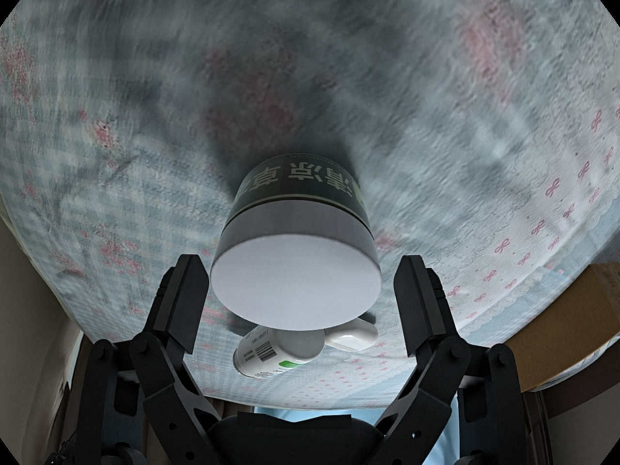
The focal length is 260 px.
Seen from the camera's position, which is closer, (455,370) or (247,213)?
(455,370)

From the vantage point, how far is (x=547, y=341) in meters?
0.24

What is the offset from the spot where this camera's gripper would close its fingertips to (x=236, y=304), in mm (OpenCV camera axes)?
(-27, 19, -8)

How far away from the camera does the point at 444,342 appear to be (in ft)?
0.22

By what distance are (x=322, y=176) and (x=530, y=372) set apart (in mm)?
440

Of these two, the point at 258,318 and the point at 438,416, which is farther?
the point at 258,318

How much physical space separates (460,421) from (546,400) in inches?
67.62

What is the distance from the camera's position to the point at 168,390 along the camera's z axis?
0.175 feet

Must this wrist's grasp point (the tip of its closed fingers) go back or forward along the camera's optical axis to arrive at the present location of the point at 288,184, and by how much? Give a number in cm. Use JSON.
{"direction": "back", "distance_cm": 1.9}

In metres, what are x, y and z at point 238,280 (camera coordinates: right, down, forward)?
(-0.026, 0.018, 0.090)

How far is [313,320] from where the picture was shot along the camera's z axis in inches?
4.38

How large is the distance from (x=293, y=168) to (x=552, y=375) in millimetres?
431

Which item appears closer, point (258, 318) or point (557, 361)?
point (258, 318)

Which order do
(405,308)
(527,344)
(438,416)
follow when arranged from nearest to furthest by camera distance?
(438,416) < (405,308) < (527,344)

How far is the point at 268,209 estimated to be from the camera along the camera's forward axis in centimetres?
8.3

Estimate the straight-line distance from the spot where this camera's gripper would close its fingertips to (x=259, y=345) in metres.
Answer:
0.11

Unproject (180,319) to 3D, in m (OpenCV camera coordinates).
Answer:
(-0.047, 0.032, 0.082)

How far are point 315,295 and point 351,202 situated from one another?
0.125 feet

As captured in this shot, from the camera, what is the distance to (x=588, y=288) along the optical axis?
181 millimetres

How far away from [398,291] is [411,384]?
4.1 cm

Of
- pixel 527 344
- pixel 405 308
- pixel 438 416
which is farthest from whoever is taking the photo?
pixel 527 344

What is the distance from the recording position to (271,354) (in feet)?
0.58

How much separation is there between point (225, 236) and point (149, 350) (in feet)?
0.16

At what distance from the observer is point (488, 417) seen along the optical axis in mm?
51

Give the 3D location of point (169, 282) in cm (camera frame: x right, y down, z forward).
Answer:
(-5.3, 1.9, 8.6)

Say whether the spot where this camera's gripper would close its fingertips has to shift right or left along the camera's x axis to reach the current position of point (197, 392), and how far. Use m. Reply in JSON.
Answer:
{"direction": "left", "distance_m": 0.036}

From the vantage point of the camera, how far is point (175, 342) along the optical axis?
3.06 inches
